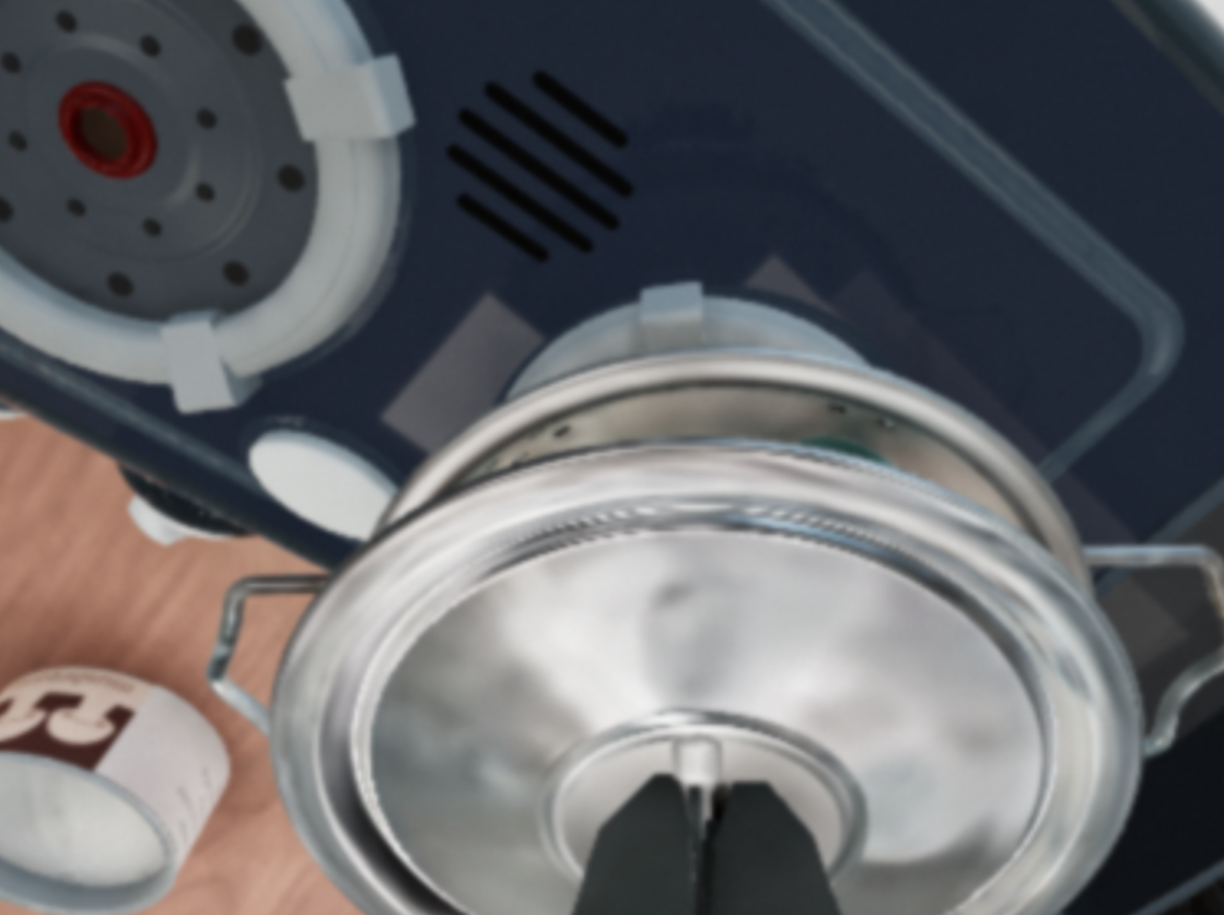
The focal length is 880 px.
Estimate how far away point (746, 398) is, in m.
0.124
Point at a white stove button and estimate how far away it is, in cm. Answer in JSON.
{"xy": [352, 483], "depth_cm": 15.7}
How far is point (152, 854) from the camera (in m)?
0.247
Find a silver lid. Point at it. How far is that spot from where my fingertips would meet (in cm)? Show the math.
Where the fingertips would meet: at (699, 840), depth ≈ 10.0 cm
Silver lid: at (421, 683), depth ≈ 9.6 cm
Forward = object depth − fingertip depth = 9.6 − 10.0 = -0.4 cm
Right of the fingertips ≈ -3.0 cm
Down from the fingertips ≈ -1.9 cm
Straight-line distance = √(forward² + right² + down²) = √((-0.4)² + (-3.0)² + (-1.9)²) = 3.6 cm
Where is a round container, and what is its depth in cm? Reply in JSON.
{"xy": [119, 811], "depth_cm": 23.8}
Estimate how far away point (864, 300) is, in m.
0.144
